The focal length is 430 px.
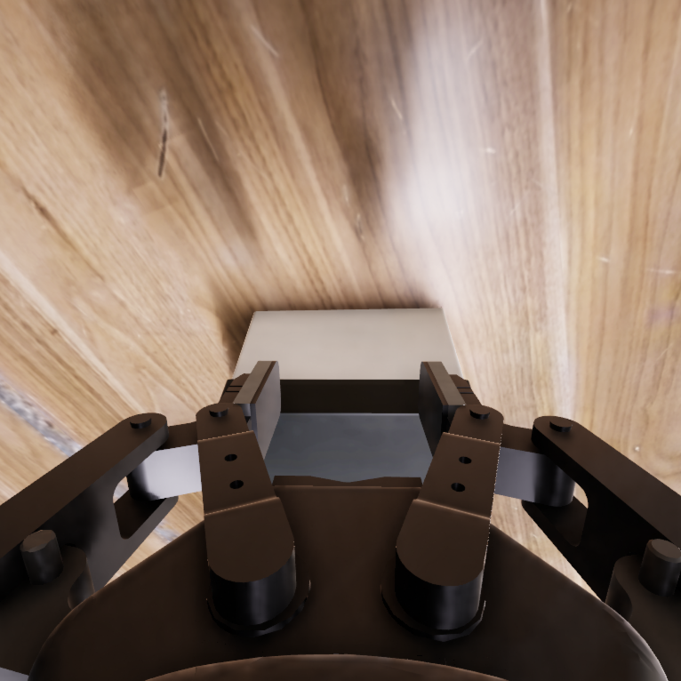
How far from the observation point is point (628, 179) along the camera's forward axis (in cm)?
20.2

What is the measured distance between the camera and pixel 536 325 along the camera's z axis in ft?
0.828

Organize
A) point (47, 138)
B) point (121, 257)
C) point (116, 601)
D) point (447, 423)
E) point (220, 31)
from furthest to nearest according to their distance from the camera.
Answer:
point (121, 257), point (47, 138), point (220, 31), point (447, 423), point (116, 601)

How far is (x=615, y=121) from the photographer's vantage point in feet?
0.614

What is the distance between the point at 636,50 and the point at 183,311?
9.70 inches

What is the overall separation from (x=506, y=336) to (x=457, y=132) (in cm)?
12.2

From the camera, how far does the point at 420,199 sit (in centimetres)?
20.9

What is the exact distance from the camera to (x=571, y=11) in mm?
165

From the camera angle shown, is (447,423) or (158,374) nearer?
(447,423)

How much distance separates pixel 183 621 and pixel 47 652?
1.7cm

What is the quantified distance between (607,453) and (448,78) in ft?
0.522

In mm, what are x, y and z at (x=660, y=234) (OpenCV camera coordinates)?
(163, -54, 217)

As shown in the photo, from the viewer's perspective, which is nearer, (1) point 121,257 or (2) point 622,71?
(2) point 622,71

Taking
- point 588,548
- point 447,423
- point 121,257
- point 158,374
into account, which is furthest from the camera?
point 158,374

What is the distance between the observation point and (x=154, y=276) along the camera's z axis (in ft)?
0.780

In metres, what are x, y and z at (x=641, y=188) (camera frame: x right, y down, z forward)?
(0.143, -0.072, 0.204)

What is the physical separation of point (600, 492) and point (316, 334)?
160 millimetres

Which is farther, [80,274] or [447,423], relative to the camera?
[80,274]

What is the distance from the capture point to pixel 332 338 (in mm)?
225

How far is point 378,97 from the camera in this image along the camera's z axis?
18.4 cm

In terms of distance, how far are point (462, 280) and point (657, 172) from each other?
99mm

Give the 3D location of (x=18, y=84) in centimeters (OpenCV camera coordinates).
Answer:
(-13.8, -10.9, 18.4)

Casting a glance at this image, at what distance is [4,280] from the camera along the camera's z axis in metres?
0.241
